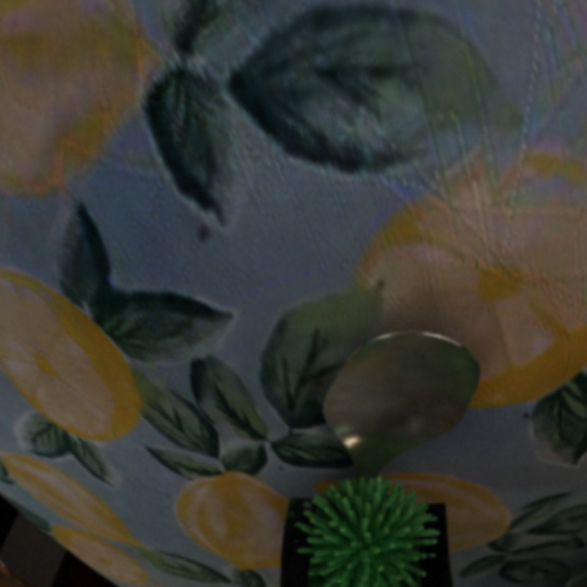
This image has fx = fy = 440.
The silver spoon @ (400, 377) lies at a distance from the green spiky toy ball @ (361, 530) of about 3.9 centimeters.
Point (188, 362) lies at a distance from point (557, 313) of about 10.6 centimeters.
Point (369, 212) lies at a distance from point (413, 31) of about 4.1 centimeters.
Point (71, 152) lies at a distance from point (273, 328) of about 7.2 centimeters.
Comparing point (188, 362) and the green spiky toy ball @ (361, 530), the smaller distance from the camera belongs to the green spiky toy ball @ (361, 530).
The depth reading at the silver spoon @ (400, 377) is 10.4 centimeters.
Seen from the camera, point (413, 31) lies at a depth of 7.3 centimeters.
